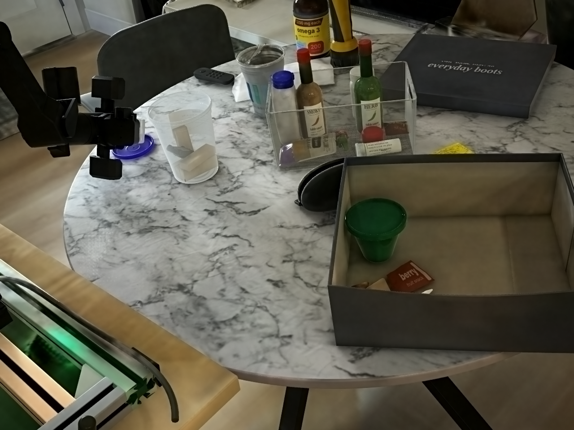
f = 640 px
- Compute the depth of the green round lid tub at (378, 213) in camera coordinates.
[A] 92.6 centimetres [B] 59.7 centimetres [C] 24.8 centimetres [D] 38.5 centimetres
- [A] 92.6 centimetres
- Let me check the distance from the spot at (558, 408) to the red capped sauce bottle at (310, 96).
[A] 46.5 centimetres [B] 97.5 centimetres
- [B] 97.5 centimetres
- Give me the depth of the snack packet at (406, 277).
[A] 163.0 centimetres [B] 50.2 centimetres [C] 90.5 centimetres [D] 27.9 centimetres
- [C] 90.5 centimetres
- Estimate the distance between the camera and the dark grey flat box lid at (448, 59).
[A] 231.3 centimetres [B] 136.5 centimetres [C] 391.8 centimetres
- [B] 136.5 centimetres
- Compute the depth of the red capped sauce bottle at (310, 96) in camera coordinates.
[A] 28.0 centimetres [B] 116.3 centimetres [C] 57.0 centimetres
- [B] 116.3 centimetres
